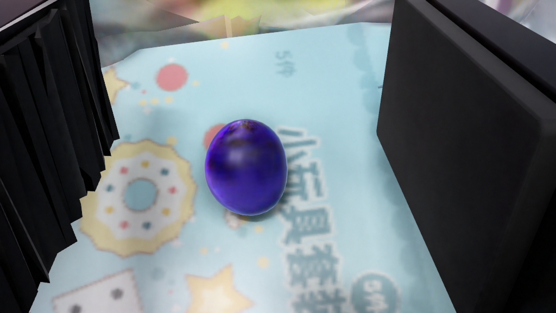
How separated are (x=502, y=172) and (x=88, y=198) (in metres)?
0.09

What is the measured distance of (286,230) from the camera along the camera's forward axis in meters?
0.10

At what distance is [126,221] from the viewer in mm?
102

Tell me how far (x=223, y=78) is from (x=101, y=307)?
6.1 centimetres

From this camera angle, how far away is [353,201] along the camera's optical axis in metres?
0.10

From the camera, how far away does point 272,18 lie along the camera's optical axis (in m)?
0.13

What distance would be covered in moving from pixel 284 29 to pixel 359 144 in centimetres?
4.3

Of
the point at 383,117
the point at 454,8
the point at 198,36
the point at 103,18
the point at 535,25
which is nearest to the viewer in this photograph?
the point at 454,8

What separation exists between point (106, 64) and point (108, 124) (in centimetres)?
4.1

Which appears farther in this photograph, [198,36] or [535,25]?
[535,25]

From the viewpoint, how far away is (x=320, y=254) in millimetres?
99

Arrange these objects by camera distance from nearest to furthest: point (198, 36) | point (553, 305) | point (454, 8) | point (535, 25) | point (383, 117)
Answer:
point (553, 305), point (454, 8), point (383, 117), point (198, 36), point (535, 25)

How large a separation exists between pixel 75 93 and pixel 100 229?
45 mm

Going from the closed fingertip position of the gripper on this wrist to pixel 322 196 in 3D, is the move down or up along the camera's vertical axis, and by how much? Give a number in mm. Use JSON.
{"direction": "down", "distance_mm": 25}

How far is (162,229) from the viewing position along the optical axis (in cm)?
10.1

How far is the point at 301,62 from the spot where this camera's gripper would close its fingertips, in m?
0.04

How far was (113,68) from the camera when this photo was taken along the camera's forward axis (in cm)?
11.7

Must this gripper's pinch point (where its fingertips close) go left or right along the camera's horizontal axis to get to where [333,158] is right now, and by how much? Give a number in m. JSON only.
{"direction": "right", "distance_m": 0.019}

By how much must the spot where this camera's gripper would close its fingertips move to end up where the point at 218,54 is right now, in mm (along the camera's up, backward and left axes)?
(11, -38, 10)

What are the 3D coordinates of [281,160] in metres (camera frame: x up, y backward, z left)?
(-0.001, -0.094, -0.001)

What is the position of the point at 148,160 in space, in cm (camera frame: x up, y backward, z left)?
(-0.1, -10.7, 3.1)

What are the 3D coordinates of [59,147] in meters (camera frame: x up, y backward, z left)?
(0.001, -0.061, 0.030)

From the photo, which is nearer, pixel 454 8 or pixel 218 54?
pixel 454 8

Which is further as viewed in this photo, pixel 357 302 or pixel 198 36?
pixel 198 36

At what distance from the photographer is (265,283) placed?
0.10 m

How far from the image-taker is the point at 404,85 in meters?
0.07

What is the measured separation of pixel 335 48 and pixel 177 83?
0.04 metres
